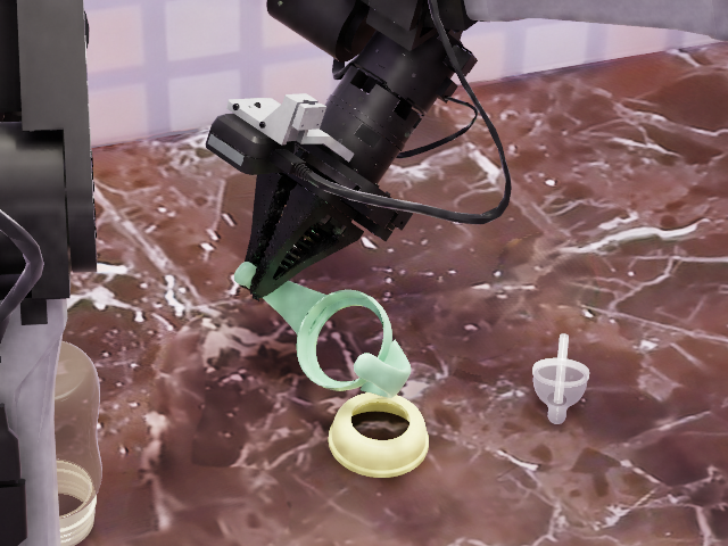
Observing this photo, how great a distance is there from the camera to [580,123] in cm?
141.7

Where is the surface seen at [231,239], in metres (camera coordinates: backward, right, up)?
(-1.269, -0.097, 0.025)

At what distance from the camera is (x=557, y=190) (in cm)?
134.1

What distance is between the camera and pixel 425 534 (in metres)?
1.053

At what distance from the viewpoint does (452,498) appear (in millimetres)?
1078

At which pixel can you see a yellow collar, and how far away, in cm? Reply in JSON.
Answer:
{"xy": [344, 447], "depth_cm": 109.0}

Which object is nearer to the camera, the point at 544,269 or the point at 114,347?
the point at 114,347

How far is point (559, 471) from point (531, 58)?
0.477m

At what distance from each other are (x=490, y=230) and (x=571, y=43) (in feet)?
0.833

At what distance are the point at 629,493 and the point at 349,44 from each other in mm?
336

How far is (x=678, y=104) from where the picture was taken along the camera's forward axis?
57.02 inches

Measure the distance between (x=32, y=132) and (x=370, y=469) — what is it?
0.458 metres

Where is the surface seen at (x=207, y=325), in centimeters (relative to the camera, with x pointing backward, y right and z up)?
(-119.2, -10.8, -3.6)

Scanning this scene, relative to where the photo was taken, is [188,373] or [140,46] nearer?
[188,373]

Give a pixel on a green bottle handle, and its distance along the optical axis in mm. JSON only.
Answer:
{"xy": [294, 302], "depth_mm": 1131}

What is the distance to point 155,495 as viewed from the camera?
106.5 centimetres

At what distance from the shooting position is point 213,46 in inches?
52.97

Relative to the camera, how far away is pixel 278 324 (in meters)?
1.197

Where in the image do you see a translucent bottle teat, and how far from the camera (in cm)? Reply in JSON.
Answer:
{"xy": [556, 391], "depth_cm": 112.8}

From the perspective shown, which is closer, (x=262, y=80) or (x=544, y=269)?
(x=544, y=269)
